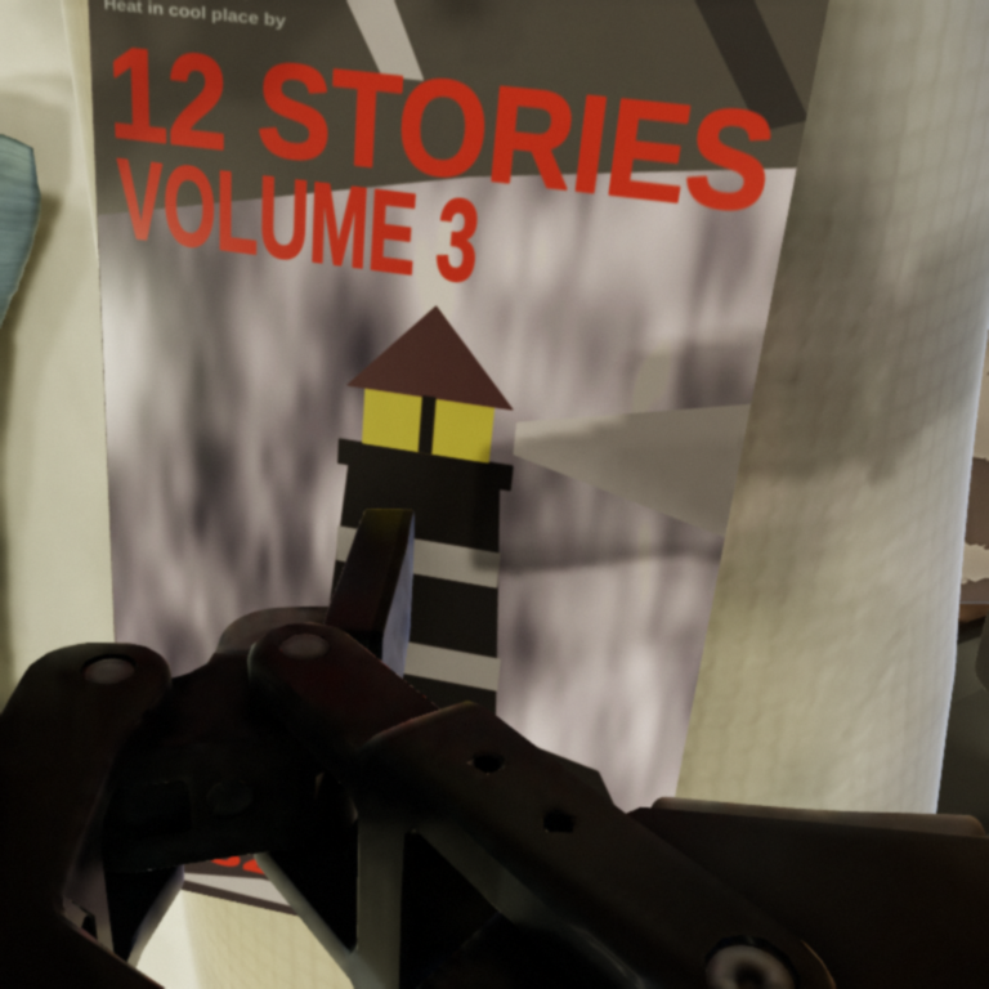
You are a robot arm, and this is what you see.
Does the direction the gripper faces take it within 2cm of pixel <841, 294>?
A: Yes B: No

B

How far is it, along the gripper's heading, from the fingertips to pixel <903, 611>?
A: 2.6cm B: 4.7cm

B

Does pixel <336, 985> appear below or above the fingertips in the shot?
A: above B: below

B

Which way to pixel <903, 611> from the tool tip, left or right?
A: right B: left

A

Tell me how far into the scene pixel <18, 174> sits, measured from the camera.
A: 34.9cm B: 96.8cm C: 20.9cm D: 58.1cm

A

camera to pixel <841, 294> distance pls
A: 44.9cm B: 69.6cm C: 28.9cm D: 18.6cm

D

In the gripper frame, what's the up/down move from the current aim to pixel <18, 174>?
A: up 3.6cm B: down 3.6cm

A

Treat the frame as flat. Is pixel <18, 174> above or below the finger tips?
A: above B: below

A

